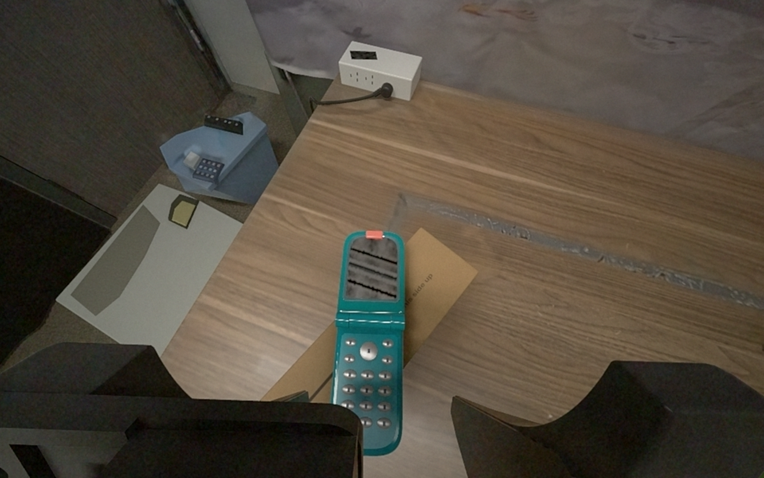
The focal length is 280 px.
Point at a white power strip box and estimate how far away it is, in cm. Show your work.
Position in the image: (402, 78)
Endpoints: (338, 62), (418, 80)
Apparent size = sqrt((418 - 338)^2 + (80 - 62)^2) = 82 px
Real size ≈ 14.9 cm
Depth = focal length * real size / apparent size = 280 * 14.9 / 82 = 50.9 cm
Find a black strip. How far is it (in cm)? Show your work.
Position in the image: (232, 126)
Endpoints: (204, 119), (243, 128)
Apparent size = sqrt((243 - 204)^2 + (128 - 119)^2) = 40 px
Real size ≈ 17.3 cm
Depth = focal length * real size / apparent size = 280 * 17.3 / 40 = 121.1 cm
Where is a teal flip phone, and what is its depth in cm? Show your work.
Position in the image: (364, 269)
Endpoints: (335, 343), (402, 344)
Apparent size = sqrt((402 - 335)^2 + (344 - 343)^2) = 67 px
Real size ≈ 4.9 cm
Depth = focal length * real size / apparent size = 280 * 4.9 / 67 = 20.5 cm
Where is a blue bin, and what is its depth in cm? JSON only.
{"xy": [260, 161], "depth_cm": 125.0}
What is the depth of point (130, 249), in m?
1.084
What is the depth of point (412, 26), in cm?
48.2
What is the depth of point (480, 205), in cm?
43.0
